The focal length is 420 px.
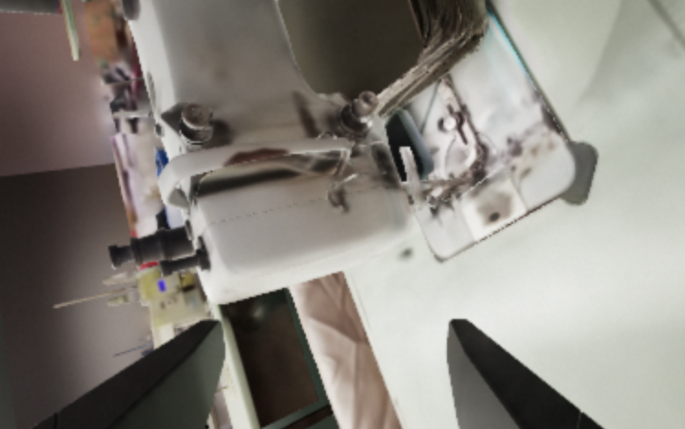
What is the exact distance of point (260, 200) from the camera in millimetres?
230

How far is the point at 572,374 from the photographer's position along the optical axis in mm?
297

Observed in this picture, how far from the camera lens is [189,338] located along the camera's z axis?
8.5cm

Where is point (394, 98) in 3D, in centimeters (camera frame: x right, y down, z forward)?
(5.0, -10.9, 38.7)

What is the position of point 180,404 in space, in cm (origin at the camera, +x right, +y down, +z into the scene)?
(-2.9, 3.4, 7.7)

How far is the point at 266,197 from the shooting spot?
0.758 feet

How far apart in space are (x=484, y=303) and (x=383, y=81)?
0.210 m

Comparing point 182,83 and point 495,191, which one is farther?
point 495,191

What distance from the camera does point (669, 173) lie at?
218 millimetres

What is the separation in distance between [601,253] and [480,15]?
17.6 centimetres

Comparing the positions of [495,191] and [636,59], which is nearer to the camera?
[636,59]

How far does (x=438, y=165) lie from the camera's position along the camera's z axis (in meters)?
0.380

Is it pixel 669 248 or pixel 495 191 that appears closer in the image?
pixel 669 248

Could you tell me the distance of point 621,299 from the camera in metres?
0.254

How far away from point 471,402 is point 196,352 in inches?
2.07

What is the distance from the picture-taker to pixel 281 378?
1.851m

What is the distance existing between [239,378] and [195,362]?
1731mm

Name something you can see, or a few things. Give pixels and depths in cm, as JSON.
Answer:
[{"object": "white sewing machine", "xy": [224, 65], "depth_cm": 24.6}, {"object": "sewing machine slide plate", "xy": [497, 204], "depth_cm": 32.7}]
